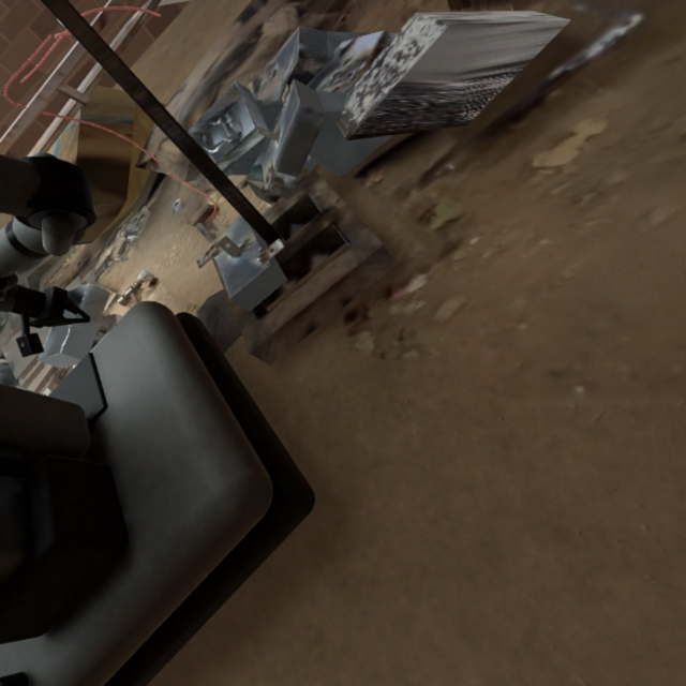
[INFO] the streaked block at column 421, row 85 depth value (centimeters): 63.7
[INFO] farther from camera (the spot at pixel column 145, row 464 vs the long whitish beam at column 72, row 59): long whitish beam at column 72, row 59
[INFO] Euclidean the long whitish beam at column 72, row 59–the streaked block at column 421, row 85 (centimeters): 73.9
